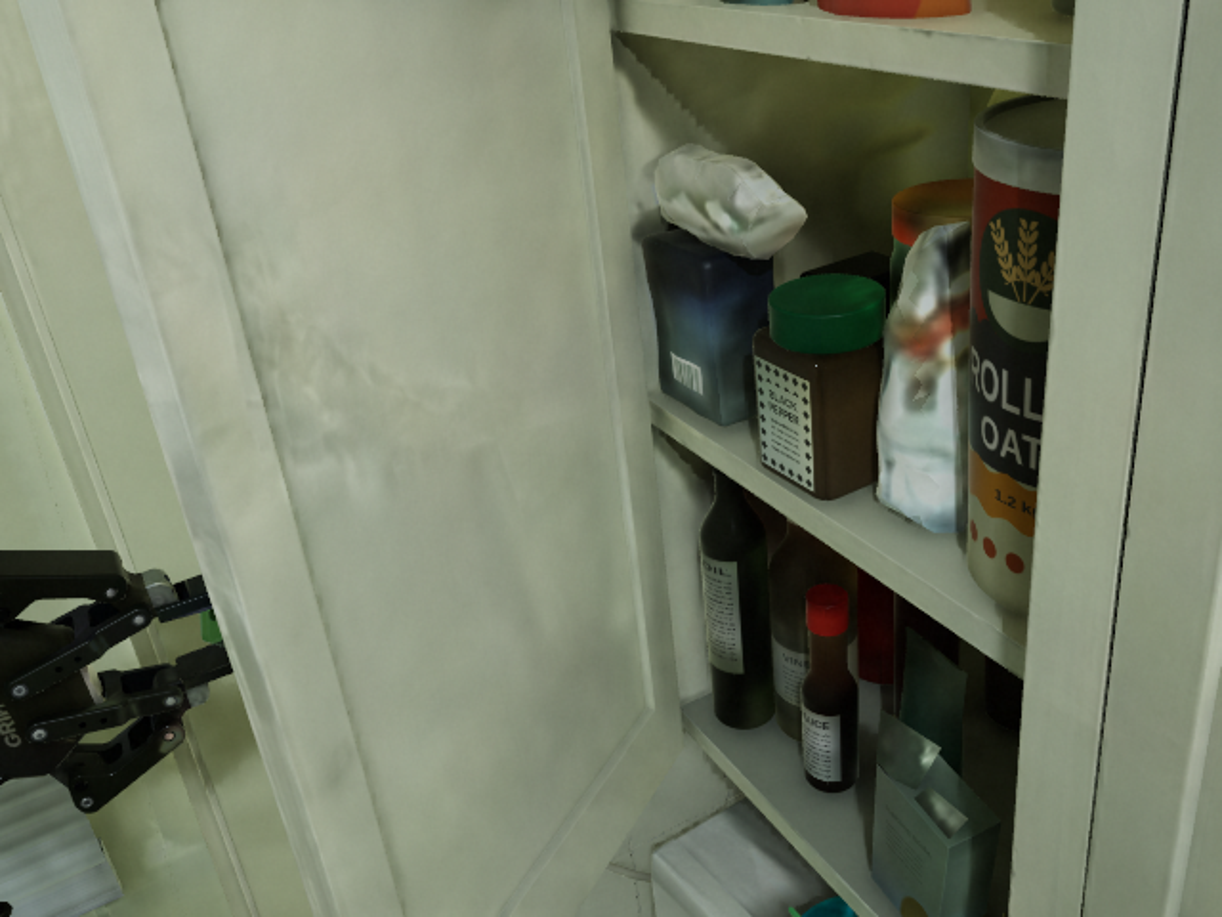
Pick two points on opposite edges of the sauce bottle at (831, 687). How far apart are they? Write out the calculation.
Physical span ≈ 4.2 cm
Endpoints: (800, 689), (857, 686)
Apparent span = √((857 − 800)² + (689 − 686)²) = 57 px
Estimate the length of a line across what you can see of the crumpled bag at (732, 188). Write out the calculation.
Physical span ≈ 6.0 cm
Endpoints: (706, 242), (747, 158)
Apparent span = √((747 − 706)² + (242 − 158)²) = 93 px
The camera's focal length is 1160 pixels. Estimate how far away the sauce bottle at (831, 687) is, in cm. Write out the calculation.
Distance from the camera = focal length × physical span / apparent span = 1160 × 4.2 / 57 = 85.5 cm
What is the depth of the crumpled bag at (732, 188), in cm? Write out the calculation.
Distance from the camera = focal length × physical span / apparent span = 1160 × 6.0 / 93 = 74.8 cm
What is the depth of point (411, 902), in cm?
67.6
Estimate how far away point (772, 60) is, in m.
0.828
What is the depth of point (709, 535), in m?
0.911
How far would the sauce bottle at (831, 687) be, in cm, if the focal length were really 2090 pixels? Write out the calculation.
Distance from the camera = focal length × physical span / apparent span = 2090 × 4.2 / 57 = 154.0 cm
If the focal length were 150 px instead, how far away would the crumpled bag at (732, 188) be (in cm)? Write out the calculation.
Distance from the camera = focal length × physical span / apparent span = 150 × 6.0 / 93 = 9.7 cm
